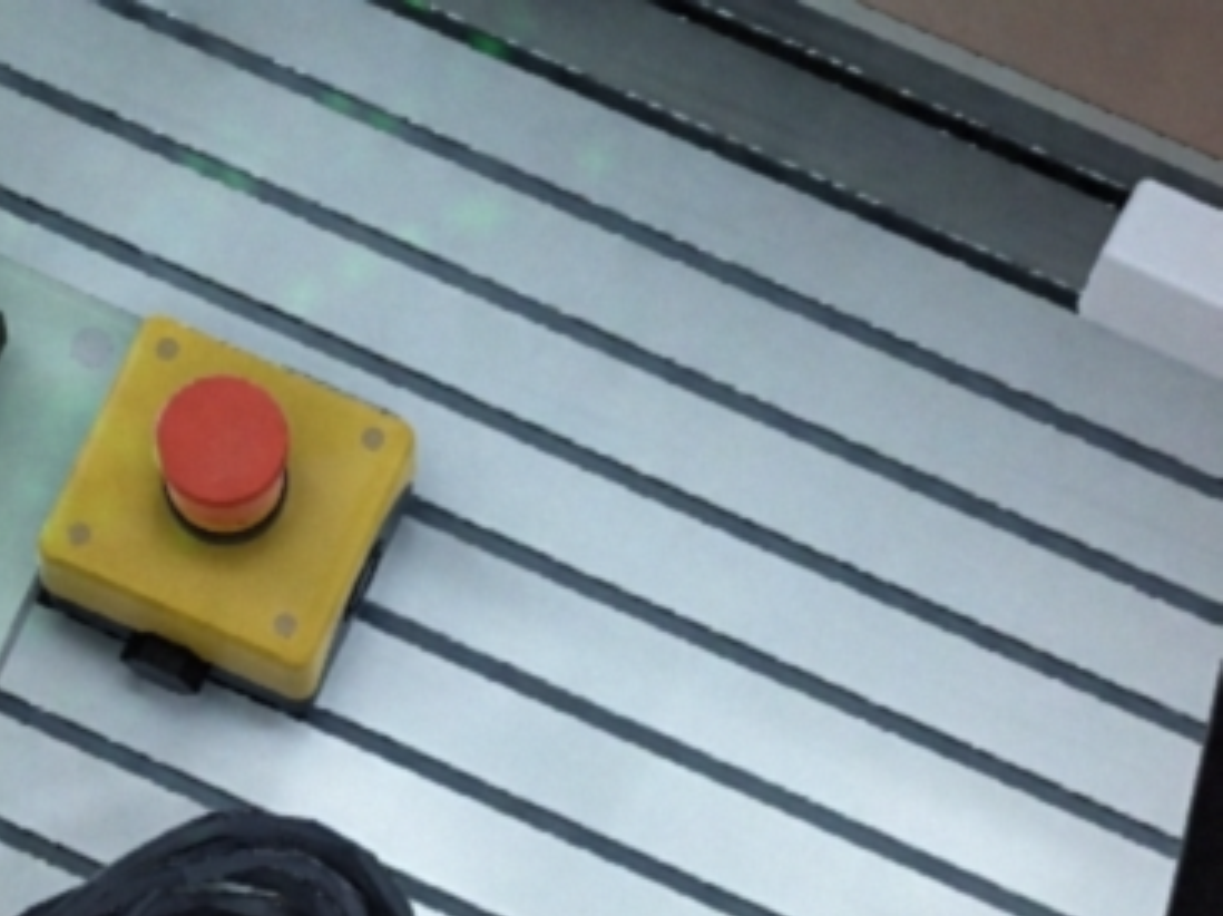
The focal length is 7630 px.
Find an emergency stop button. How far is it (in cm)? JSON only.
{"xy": [255, 553], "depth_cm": 188.1}
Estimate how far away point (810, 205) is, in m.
1.95
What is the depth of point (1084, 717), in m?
1.92
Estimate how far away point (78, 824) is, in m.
1.93
